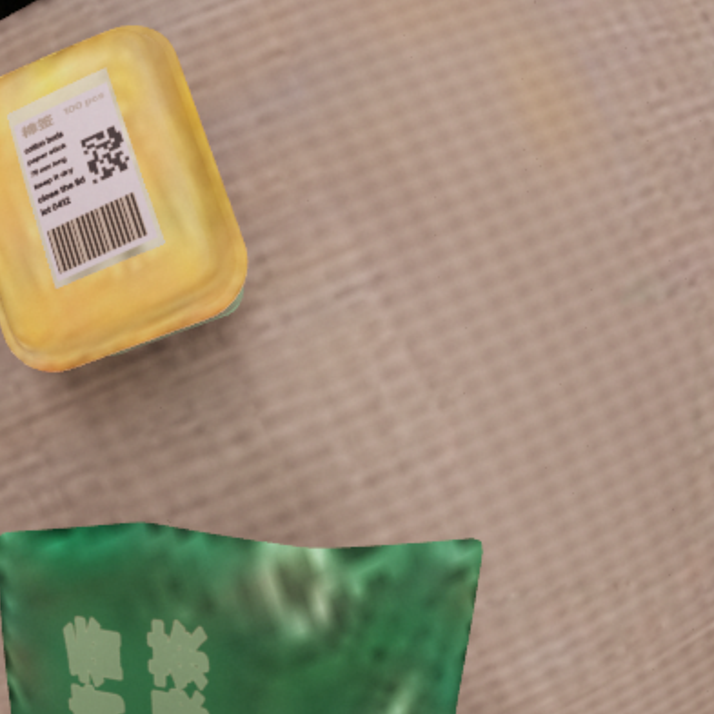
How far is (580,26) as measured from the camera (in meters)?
0.249

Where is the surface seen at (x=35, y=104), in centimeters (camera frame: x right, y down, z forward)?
(-8.4, -6.7, 15.5)

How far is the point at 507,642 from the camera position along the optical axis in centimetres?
24.1

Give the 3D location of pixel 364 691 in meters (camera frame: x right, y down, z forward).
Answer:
(0.003, 0.060, 0.112)

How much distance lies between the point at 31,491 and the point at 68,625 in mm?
138

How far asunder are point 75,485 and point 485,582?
0.510 ft

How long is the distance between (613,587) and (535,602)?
0.110ft

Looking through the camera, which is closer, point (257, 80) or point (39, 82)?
point (39, 82)

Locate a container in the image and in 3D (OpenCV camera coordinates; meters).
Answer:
(97, 260), at (-0.064, -0.023, 0.156)

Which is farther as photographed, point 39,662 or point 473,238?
point 473,238

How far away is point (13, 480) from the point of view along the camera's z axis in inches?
8.90

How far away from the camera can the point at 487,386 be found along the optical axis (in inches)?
9.52

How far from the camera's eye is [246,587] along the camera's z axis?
4.37 inches

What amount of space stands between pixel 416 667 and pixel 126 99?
0.486 feet

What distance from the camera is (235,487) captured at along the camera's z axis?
23.3 cm

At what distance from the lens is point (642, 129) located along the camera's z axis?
250mm

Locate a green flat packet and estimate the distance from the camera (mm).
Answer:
[311,698], 111 mm

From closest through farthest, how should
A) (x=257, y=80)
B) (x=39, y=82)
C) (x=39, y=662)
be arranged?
(x=39, y=662), (x=39, y=82), (x=257, y=80)

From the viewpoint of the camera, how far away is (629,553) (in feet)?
0.807
